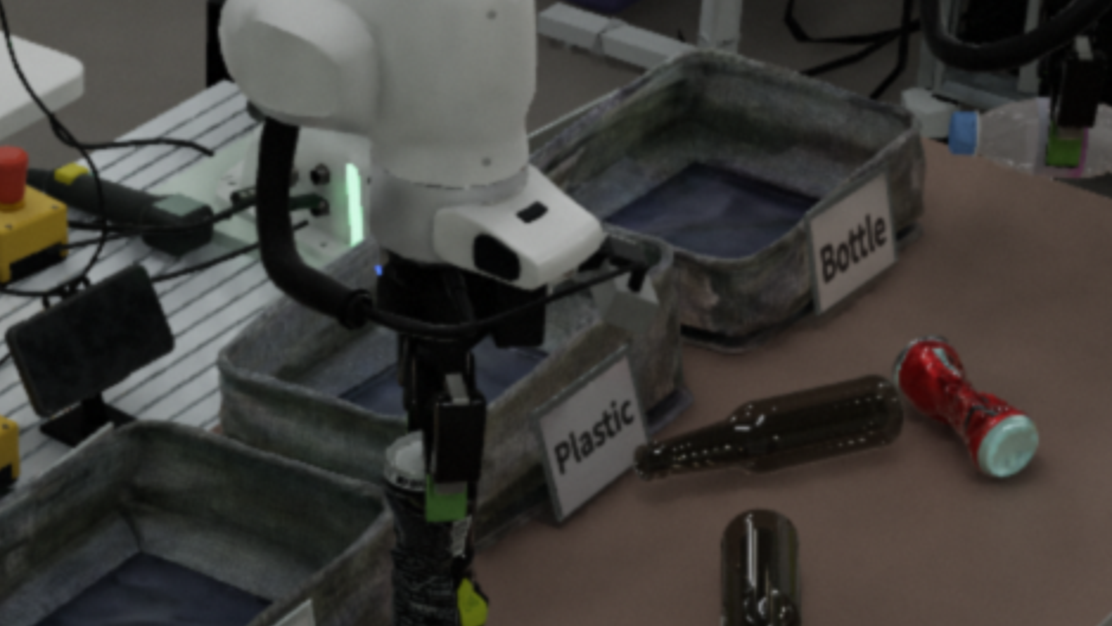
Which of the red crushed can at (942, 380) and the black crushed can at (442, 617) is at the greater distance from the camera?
The red crushed can sits farther back.
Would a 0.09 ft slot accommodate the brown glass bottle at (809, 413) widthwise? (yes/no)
No.
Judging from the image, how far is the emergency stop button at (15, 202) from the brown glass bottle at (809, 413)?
That's roughly 2.6 ft.
